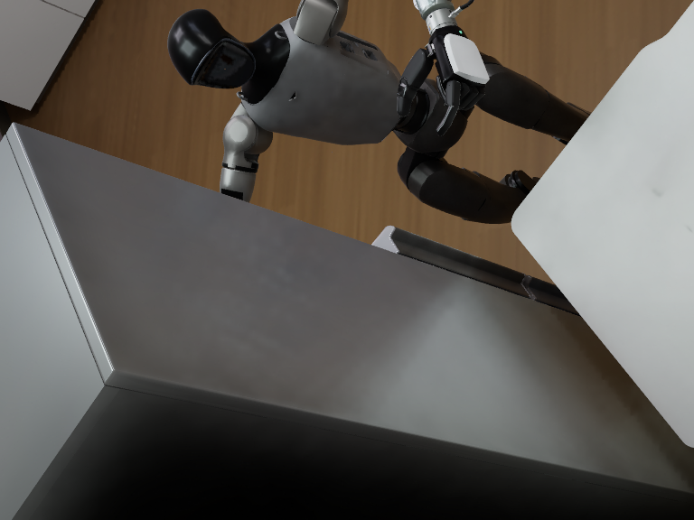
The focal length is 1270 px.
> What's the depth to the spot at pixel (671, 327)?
Roughly 2.01 meters.
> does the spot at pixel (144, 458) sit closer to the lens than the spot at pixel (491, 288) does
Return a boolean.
True
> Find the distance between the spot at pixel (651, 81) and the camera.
Roughly 2.16 meters.
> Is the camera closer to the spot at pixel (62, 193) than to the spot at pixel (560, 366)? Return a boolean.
True
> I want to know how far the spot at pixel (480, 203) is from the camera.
Roughly 2.66 meters.
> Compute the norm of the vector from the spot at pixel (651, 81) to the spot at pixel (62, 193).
Roughly 1.08 meters.
